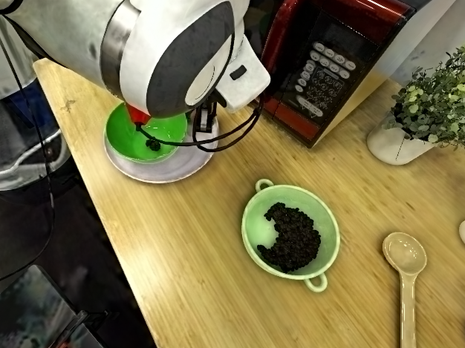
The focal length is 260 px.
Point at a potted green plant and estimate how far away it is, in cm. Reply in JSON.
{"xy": [388, 143], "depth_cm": 49.8}
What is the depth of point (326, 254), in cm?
42.1
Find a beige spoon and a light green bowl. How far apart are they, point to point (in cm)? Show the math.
Beige spoon: at (405, 260), depth: about 44.2 cm
Light green bowl: at (261, 227), depth: about 47.2 cm
Gap in the image plane: about 24.5 cm
Depth gap = 47.2 - 44.2 = 3.0 cm
Total distance = sqrt(gap in the image plane^2 + depth gap^2) = sqrt(24.5^2 + 3.0^2) = 24.7 cm
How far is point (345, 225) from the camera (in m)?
0.475
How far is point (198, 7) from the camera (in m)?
0.189
